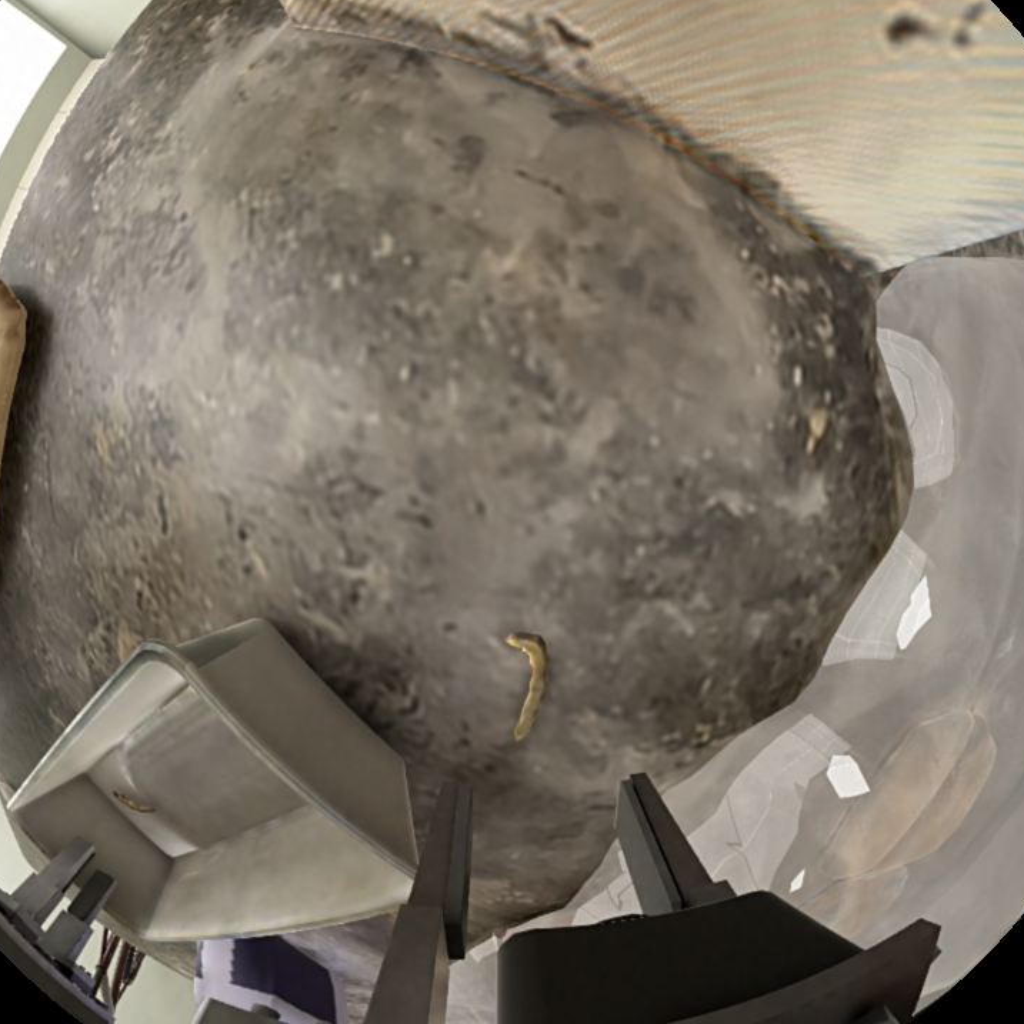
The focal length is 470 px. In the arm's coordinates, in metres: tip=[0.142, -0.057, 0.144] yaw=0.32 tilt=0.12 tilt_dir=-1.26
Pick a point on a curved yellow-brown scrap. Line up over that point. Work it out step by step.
Curved yellow-brown scrap: pixel (531, 704)
Going straight down, the gripper lands at: (525, 647)
Gap right in the picture ≈ 0.004 m
Gap up in the picture ≈ -0.029 m
Picture right, in the arm's axes = (cos(yaw), sin(yaw)) = (cos(0.32), sin(0.32)) = (0.949, 0.315)
Picture up, in the arm's axes = (-sin(yaw), cos(yaw)) = (-0.315, 0.949)
Move = gap right × picture right + gap up × picture up = 0.004 × (0.949, 0.315) + (-0.029) × (-0.315, 0.949) = (0.013, -0.026) m
Target = tip + move = (0.142, -0.057) + (0.013, -0.026) = (0.155, -0.083) m
Length of the move = √(0.013² + (-0.026)²) = 0.029 m
Lined up to begin with (within 0.02 m)? 0.029 ≥ 0.02, so no
